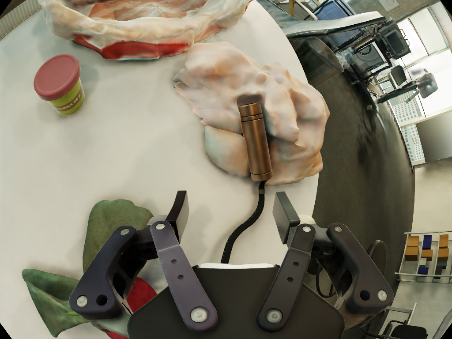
Q: I'd like to know the vertical offset, gripper frame, from my fingers' line to the metal cylinder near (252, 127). Report lengths in millimeters.
A: 43 up
Q: How far sideways must you move the gripper to be aligned with the crumpled bag near (298, 143), in millimeters?
A: 80 right
Q: Lateral offset, tool tip to the metal cylinder, in millimeters?
A: 24 right
Q: I need the offset from my fingertips to pixel (60, 99) along my own left/right, up/down and forward/back axes. Report lengths in millimeters.
A: 155 left, 92 up, 6 forward
Q: What move do the gripper fingers need, in their own frame, to reach pixel (136, 163), in millimeters?
A: 97 left, 14 up, 40 forward
Q: Which direction, left or right, aligns the end effector with pixel (292, 119)?
A: right
Q: Along the gripper's pointing direction, how far is the fingertip plane from the metal cylinder, in millimeters? Digits only.
A: 67
